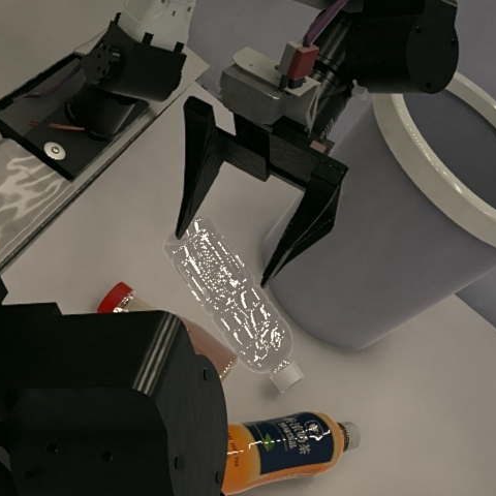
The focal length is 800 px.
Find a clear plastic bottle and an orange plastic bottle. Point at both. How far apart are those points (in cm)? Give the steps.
Clear plastic bottle: pixel (259, 332), depth ~ 83.0 cm
Orange plastic bottle: pixel (268, 442), depth ~ 74.0 cm
Offset across the image ~ 9.3 cm
Depth offset = 83.0 - 74.0 = 9.0 cm
Straight-line distance = sqrt(offset across the image**2 + depth offset**2) = sqrt(9.3**2 + 9.0**2) = 12.9 cm
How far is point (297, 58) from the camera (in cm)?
49.7
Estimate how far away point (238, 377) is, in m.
0.857
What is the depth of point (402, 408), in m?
0.980
